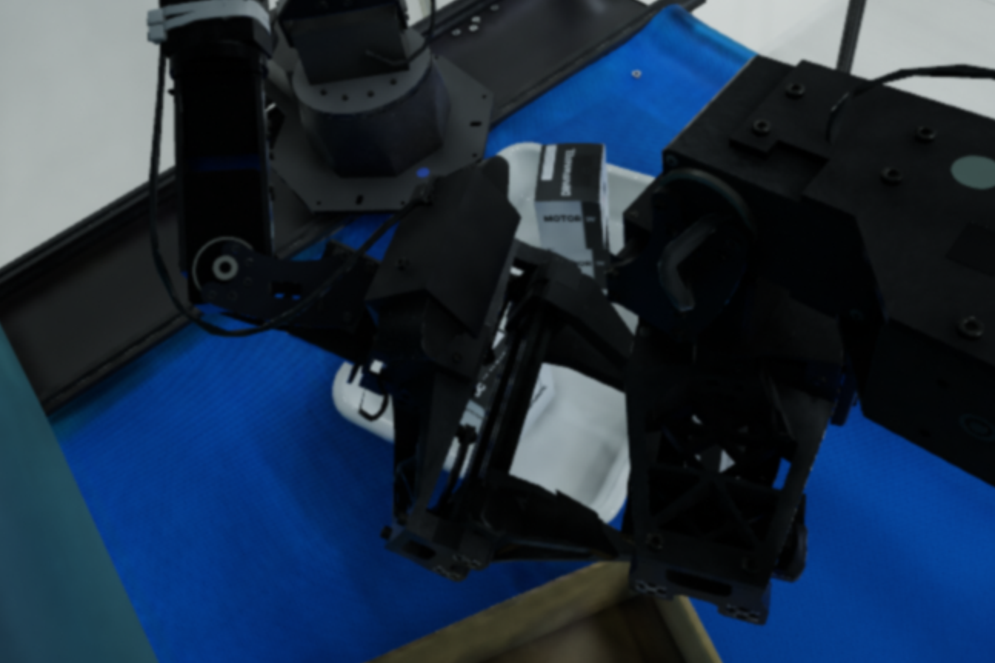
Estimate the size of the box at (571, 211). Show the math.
Actual span ≈ 8.0 cm
Endpoints: (571, 143), (571, 249)
Apparent span = 249 - 143 = 106 px
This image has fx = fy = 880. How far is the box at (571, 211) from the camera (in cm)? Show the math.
Depth = focal length * actual span / apparent span = 880 * 8.0 / 106 = 66.4 cm
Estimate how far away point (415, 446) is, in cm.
40.7
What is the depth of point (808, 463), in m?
0.283
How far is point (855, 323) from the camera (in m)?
0.217
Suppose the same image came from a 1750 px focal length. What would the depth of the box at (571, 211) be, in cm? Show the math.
Depth = focal length * actual span / apparent span = 1750 * 8.0 / 106 = 132.1 cm
